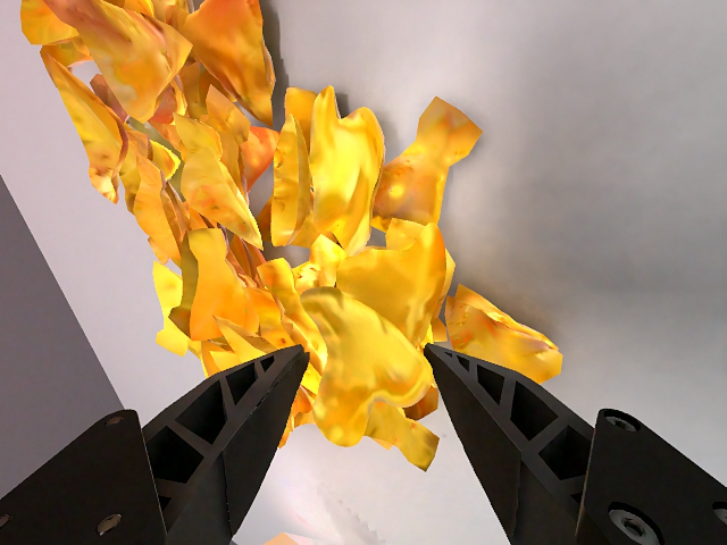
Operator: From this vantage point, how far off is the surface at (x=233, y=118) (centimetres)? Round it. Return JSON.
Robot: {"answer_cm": 14}
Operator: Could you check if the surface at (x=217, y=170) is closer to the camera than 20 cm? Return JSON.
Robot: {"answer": true}
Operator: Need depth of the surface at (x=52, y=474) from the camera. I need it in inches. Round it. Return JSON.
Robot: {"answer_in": 2}
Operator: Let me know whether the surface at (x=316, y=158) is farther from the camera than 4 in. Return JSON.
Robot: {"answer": true}
